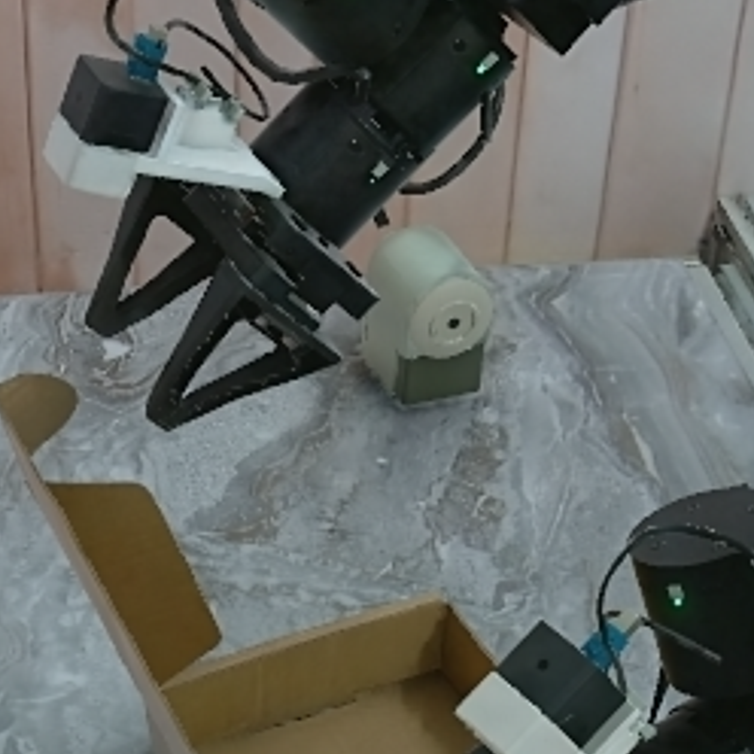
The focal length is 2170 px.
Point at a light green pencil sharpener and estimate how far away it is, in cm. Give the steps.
Position in the image: (415, 335)
Opposite edges: (427, 224), (427, 400)
Size in pixels = 400 - 224 = 176 px
Actual size ≈ 10.4 cm
Distance from the camera = focal length · actual size / size in pixels = 2170 · 10.4 / 176 = 128.2 cm
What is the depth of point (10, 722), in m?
1.093
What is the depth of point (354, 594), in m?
1.166
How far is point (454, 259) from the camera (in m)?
1.265
